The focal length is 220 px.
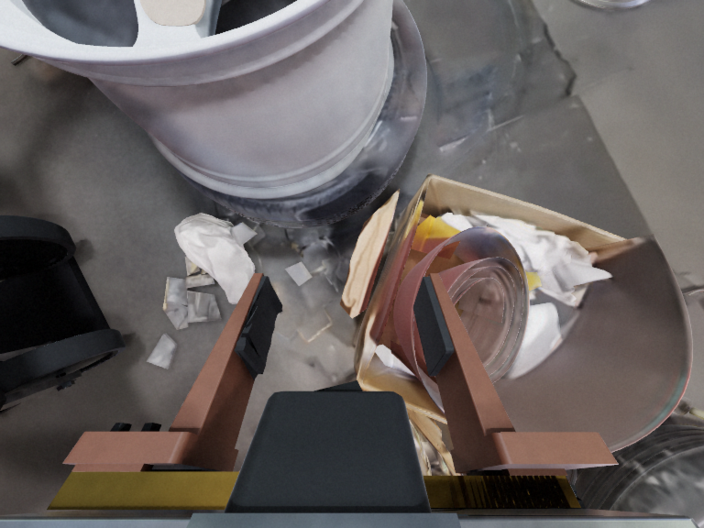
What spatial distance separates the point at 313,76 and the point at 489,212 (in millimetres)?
343

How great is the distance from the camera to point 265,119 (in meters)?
0.262

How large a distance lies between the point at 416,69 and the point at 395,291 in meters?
0.421

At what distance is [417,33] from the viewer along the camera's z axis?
435 mm

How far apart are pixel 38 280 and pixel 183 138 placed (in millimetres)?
598

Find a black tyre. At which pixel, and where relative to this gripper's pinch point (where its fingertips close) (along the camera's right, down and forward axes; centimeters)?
(318, 208), offset (-6.1, -12.0, 31.2)

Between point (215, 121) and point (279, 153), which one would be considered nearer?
point (215, 121)

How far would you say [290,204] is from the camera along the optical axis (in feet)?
1.376

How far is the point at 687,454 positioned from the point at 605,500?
178 millimetres

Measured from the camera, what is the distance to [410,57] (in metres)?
0.418

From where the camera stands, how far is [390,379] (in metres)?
0.384

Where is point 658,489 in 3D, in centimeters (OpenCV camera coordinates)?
(57.3, 42.1, 41.6)

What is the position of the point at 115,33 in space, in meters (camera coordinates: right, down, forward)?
(-0.382, -0.372, 0.359)

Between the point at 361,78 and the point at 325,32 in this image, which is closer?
the point at 325,32

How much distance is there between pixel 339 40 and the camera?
0.753 feet

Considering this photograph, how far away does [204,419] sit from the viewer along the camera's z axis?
63 mm

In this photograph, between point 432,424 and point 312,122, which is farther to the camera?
point 432,424

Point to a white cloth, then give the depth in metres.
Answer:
(199, 230), 0.426 metres

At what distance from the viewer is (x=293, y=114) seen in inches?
10.57
